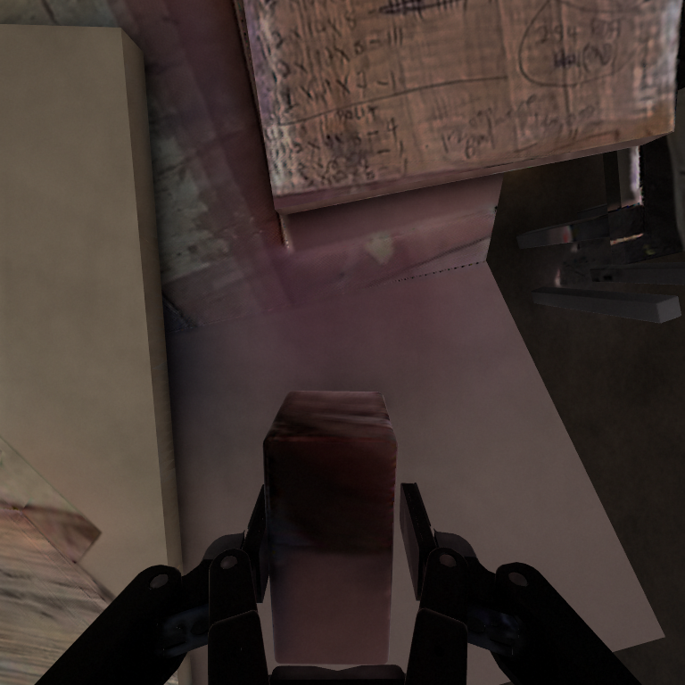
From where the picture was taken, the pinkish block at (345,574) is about 12 centimetres away.
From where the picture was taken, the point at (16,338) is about 19 centimetres away.
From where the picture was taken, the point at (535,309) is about 103 centimetres away.
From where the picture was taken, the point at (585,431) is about 111 centimetres away.
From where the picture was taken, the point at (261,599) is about 11 centimetres away.
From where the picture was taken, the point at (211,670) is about 7 centimetres away.
